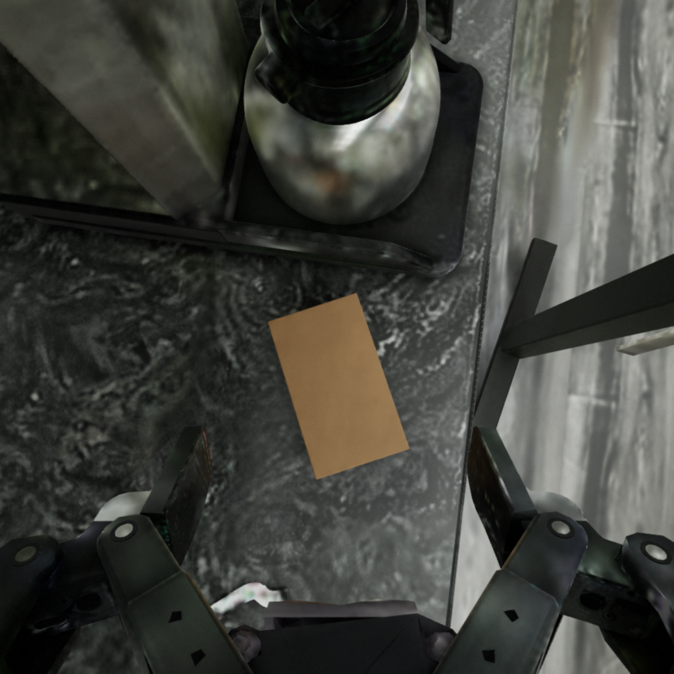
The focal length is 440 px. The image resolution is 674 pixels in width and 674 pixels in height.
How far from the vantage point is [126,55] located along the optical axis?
0.243 metres

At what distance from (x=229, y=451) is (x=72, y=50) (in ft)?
1.066

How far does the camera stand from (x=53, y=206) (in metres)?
0.412

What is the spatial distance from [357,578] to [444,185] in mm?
381

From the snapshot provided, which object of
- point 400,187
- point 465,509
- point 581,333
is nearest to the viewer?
point 400,187

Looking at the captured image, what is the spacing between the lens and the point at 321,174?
13.50 inches

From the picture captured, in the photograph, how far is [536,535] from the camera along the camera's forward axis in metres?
0.100

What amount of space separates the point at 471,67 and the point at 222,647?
0.518m

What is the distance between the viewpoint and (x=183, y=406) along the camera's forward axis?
1.409 feet

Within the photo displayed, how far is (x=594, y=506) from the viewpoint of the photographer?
1227 mm

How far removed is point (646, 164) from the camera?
135.4cm

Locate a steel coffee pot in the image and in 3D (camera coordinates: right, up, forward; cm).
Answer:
[324, 136], at (-0.9, 14.7, 32.2)

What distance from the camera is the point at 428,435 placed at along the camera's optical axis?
1.370 feet

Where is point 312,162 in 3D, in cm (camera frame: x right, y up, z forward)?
(-1.9, 13.3, 33.5)

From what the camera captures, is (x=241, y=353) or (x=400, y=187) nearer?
(x=400, y=187)

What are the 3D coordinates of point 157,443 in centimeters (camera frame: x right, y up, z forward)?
(-17.4, -10.3, 42.6)

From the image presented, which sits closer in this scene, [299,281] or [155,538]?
[155,538]

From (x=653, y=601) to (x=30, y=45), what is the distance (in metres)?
0.309
